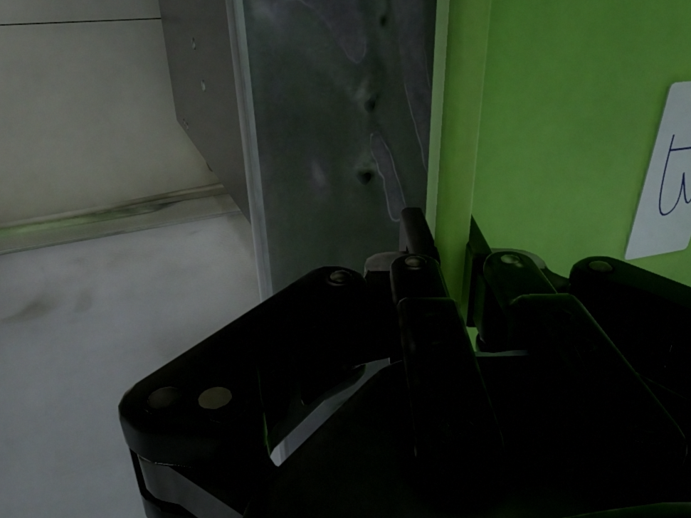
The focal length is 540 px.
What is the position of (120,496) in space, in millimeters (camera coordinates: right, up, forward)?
(-161, -170, 390)

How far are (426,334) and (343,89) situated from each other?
0.499 ft

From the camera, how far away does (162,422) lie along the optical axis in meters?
0.082

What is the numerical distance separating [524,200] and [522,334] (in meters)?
0.110

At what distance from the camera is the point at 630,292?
0.368ft

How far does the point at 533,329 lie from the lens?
97 mm

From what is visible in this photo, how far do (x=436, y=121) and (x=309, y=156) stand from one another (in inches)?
2.96

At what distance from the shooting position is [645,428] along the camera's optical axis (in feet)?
0.244

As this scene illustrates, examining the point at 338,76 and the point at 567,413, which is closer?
the point at 567,413

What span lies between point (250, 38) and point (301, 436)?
196mm

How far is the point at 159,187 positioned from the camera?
3.016 feet

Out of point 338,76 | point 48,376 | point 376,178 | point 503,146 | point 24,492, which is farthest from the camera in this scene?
point 48,376

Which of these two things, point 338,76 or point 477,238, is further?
point 338,76

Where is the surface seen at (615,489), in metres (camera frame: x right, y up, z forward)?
(0.036, -0.030, 0.072)

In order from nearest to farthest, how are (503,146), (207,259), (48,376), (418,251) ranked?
(418,251)
(503,146)
(48,376)
(207,259)

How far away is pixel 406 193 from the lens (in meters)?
0.252

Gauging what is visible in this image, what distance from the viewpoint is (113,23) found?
31.50 inches

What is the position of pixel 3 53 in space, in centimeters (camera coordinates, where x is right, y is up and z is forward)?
(-48.0, 28.9, 76.3)

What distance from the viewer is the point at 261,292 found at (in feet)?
0.843

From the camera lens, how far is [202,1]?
481mm

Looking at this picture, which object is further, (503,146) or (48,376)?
(48,376)

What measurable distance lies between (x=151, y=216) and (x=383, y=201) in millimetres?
709

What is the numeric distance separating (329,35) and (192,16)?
1.312 ft
